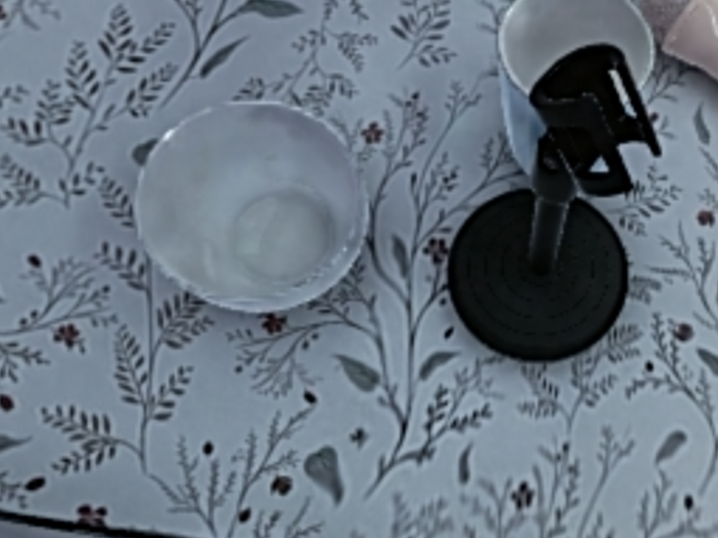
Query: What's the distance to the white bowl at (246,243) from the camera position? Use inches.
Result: 20.2 in
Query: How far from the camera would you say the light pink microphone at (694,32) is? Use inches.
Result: 18.5 in
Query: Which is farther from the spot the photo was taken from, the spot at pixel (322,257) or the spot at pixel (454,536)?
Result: the spot at pixel (322,257)
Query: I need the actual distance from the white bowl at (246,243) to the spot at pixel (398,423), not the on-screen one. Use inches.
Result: 5.7 in
